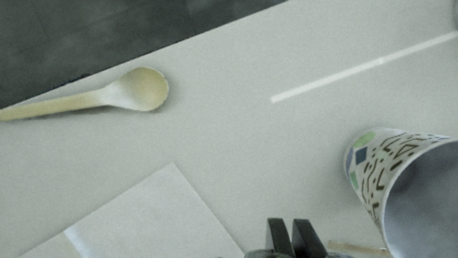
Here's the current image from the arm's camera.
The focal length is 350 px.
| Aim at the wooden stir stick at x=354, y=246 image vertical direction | down |
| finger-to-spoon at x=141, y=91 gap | 7.1 inches |
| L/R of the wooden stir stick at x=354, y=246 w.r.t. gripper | right |
